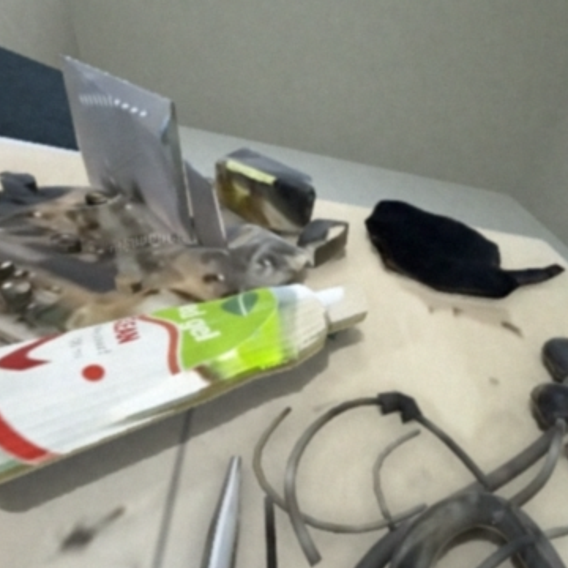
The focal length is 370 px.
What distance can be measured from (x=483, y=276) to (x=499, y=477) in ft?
0.69

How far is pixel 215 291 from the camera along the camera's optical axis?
24.2 centimetres

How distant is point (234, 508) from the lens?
135 mm

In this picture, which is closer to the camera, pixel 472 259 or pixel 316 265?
pixel 316 265

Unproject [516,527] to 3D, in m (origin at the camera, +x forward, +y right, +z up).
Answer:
(0.125, 0.097, -0.101)

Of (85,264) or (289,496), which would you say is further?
(85,264)

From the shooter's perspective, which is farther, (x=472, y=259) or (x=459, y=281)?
(x=472, y=259)

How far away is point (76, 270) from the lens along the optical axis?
0.775 feet

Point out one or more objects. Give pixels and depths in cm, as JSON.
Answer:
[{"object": "hand gel bottle", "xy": [49, 412], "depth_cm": 13.7}, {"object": "large circuit board", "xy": [168, 213], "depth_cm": 27.6}]

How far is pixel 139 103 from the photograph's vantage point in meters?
0.26

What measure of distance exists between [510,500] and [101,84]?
32.4cm

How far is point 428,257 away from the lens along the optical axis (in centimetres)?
32.6

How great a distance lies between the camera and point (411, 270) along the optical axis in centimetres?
31.2

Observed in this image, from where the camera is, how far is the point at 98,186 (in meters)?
0.31

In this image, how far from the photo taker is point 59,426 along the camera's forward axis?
5.39 inches

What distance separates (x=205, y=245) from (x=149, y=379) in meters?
0.13

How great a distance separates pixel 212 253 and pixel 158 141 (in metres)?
0.07

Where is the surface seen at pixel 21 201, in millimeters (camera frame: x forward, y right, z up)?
(283, -164, 49)
